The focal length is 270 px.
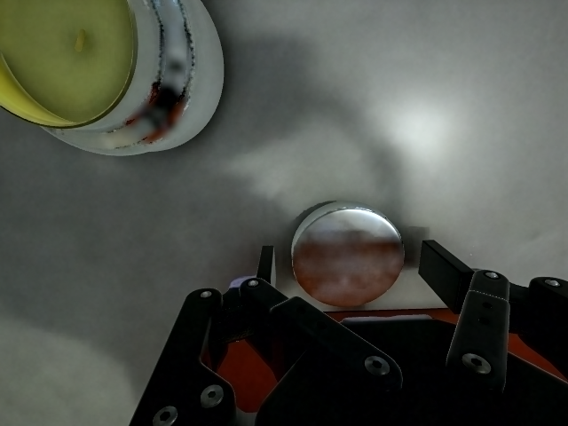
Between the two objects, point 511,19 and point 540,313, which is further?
point 511,19

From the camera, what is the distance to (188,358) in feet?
0.25

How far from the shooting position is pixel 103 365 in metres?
0.20

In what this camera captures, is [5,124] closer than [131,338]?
Yes

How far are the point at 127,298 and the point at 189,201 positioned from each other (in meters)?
0.08

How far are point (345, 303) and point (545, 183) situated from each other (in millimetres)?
130

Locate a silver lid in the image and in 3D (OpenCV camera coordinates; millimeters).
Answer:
[339,273], at (32, 35, 157)

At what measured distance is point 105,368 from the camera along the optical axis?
202 mm

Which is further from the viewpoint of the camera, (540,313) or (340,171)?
(340,171)

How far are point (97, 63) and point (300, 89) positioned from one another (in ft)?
0.28

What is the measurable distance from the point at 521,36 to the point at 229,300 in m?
0.18

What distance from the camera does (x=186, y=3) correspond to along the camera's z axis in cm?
9.5

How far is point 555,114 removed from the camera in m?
0.14

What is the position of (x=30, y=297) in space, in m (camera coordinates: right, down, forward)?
(-0.170, 0.057, 0.183)

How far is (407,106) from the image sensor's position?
0.462 feet

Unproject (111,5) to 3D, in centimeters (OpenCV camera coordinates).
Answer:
(-5.8, -6.9, 9.1)

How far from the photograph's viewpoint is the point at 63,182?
0.516 ft

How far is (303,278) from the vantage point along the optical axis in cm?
15.8
